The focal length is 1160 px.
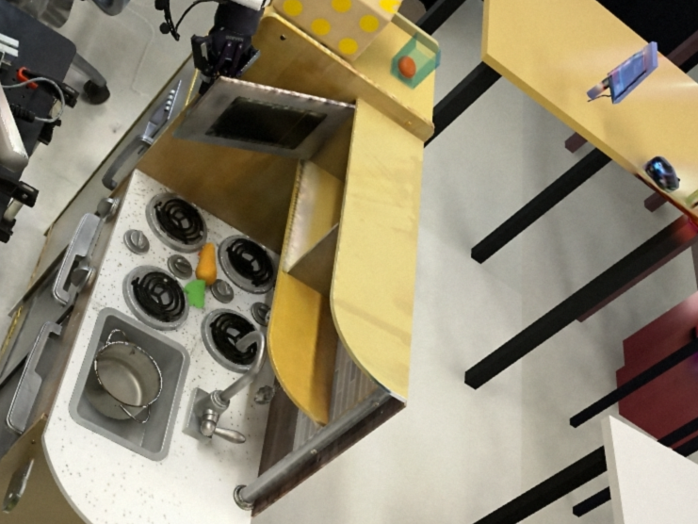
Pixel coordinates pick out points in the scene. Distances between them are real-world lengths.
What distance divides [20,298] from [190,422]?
77.7cm

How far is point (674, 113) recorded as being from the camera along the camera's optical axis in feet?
10.565

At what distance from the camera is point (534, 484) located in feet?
11.344

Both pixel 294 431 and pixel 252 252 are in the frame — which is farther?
pixel 252 252

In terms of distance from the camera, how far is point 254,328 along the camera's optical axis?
2.210m

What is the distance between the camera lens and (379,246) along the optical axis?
188.6 centimetres

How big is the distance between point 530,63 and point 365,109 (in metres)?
0.843

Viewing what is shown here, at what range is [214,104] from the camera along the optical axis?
1944 mm

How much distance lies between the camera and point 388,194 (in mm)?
1988

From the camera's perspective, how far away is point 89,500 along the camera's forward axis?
1783 millimetres

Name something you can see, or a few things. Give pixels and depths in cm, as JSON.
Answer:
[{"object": "carrot plush toy", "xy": [196, 291], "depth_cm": 216.2}, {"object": "microwave door", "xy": [232, 112], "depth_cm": 198.2}, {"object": "silver pot", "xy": [112, 384], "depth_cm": 202.1}, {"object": "tap lever", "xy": [206, 424], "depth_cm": 194.9}, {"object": "tap spout", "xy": [251, 371], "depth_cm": 191.7}, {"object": "translucent teal container", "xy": [414, 64], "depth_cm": 215.6}]

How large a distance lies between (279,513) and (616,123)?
1.275 meters

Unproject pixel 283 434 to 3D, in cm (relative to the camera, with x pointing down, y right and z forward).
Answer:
(30.1, -11.5, 202.4)

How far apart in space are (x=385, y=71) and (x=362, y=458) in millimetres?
1243

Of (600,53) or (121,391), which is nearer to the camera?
(121,391)

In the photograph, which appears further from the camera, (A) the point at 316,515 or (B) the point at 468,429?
(B) the point at 468,429

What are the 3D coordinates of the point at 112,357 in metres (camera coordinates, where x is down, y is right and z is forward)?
(0.168, -0.415, 2.037)

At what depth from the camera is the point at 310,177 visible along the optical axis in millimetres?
2184
